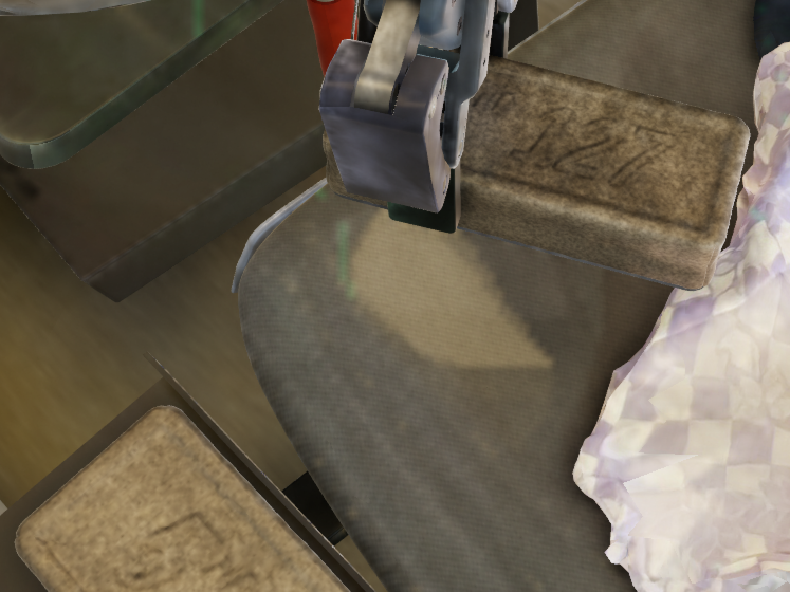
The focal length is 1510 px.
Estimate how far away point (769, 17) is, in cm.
61.5
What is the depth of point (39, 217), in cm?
133.8
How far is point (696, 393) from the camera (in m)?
0.540
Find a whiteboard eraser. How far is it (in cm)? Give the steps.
Location: (661, 155)
Opposite edges: (574, 259), (618, 86)
Span in pixels = √((618 − 574)² + (259 − 86)²) = 179 px
Actual span ≈ 5.7 cm
Distance = focal length × actual span / span in pixels = 1510 × 5.7 / 179 = 48.1 cm
